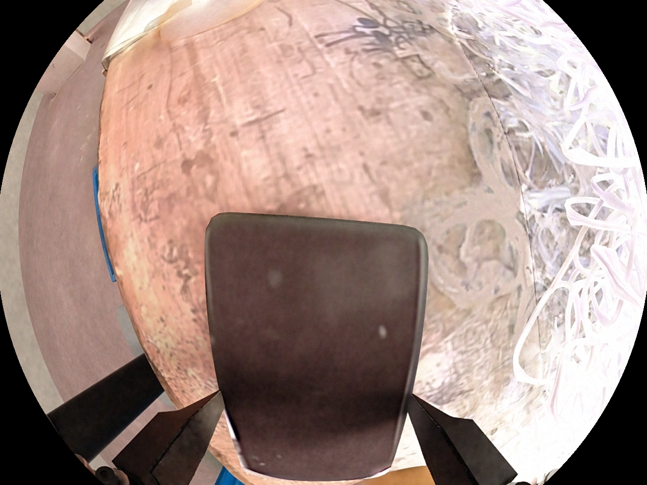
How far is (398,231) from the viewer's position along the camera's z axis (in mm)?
68

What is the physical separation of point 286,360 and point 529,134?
7.19 inches

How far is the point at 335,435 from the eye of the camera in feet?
0.23

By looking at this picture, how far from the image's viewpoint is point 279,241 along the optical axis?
6.8 centimetres

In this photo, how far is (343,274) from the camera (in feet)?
0.22

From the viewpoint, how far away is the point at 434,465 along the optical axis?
3.8 centimetres

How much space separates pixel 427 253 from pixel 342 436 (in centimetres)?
8.1

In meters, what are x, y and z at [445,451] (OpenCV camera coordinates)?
(0.033, 0.057, 0.036)

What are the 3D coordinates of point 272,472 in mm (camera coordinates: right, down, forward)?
(-26, 116, 69)

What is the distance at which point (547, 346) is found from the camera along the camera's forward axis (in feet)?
0.32

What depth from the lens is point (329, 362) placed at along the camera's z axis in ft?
0.23

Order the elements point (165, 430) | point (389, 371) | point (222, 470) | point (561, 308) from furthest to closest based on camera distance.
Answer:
point (222, 470) > point (561, 308) > point (389, 371) > point (165, 430)

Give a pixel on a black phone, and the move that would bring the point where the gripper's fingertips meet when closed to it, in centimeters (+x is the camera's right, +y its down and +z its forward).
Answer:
[346, 372], offset (1.1, -1.8, -1.1)

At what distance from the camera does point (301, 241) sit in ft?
0.22

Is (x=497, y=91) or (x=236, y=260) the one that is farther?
(x=497, y=91)

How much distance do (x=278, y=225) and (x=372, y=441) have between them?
0.10 m

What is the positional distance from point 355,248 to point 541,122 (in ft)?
0.51
